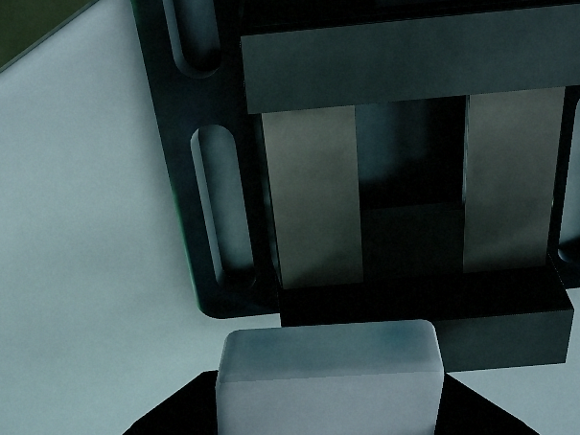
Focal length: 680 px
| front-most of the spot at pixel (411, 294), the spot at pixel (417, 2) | the spot at pixel (417, 2) |
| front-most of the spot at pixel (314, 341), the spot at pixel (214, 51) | the spot at pixel (314, 341) |
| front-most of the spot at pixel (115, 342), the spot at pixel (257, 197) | the spot at pixel (257, 197) |
